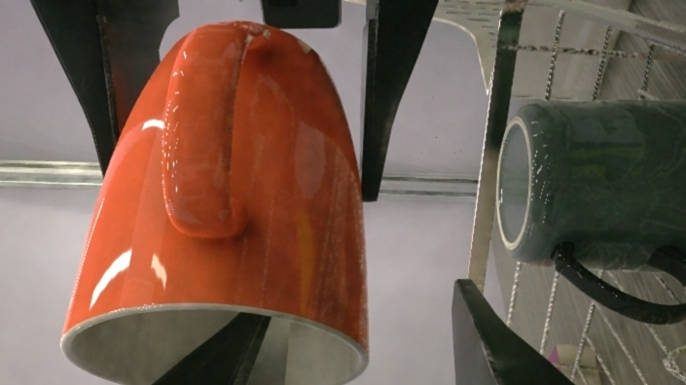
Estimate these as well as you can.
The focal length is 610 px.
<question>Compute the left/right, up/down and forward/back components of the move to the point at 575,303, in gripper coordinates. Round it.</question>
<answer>19 cm right / 15 cm down / 32 cm forward</answer>
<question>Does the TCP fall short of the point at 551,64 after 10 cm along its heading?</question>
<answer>Yes</answer>
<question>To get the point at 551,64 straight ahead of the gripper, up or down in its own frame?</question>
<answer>Up</answer>
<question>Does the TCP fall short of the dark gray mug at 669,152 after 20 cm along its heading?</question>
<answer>No</answer>
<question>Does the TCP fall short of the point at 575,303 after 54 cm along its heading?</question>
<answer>No</answer>
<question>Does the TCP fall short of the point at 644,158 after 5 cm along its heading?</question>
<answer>Yes</answer>
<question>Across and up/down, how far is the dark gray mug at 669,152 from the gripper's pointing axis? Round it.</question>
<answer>14 cm right / 3 cm up</answer>
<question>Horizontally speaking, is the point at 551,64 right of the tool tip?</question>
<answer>Yes</answer>
